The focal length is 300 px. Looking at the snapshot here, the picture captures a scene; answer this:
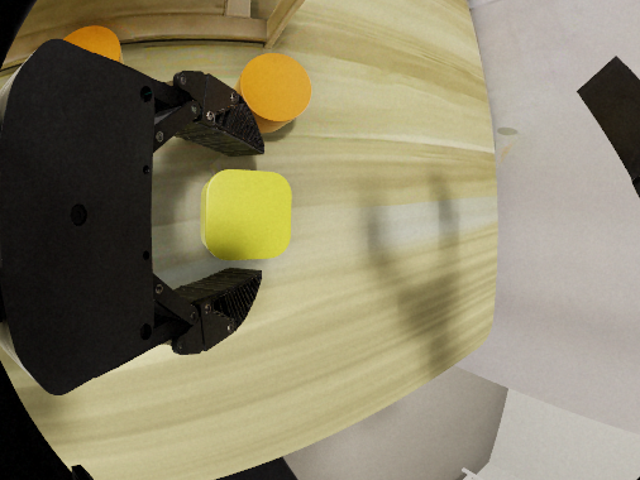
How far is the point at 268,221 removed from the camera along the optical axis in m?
0.184

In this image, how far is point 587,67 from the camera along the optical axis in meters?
0.227

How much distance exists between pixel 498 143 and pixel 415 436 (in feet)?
6.002

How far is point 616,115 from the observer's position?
6.0cm

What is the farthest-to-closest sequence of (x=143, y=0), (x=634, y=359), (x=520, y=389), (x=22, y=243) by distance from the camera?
(x=520, y=389), (x=634, y=359), (x=143, y=0), (x=22, y=243)

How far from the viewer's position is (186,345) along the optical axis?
0.371 feet

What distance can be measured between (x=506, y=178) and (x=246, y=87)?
1.324ft

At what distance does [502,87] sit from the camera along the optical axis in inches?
13.70

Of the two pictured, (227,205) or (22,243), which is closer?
(22,243)

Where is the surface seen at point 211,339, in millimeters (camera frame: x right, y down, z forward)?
(-53, 47, 132)

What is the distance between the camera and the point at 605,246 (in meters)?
0.265

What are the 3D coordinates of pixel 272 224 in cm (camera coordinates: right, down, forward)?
(-3.0, -1.0, 18.5)

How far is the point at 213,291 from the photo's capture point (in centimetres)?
14.1

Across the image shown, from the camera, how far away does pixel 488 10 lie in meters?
0.329

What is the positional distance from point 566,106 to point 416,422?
1.810 metres

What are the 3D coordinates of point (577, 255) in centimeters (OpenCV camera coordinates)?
(36.0, 2.1, 30.5)

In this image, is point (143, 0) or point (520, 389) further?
point (520, 389)

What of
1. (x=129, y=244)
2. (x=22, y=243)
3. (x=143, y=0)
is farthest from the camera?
(x=143, y=0)

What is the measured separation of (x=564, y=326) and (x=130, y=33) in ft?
2.021

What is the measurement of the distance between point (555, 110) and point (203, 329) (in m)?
0.457

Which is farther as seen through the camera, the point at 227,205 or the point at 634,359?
the point at 634,359

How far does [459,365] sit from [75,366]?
2.147 ft

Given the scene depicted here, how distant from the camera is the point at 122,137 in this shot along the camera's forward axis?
2.52 inches
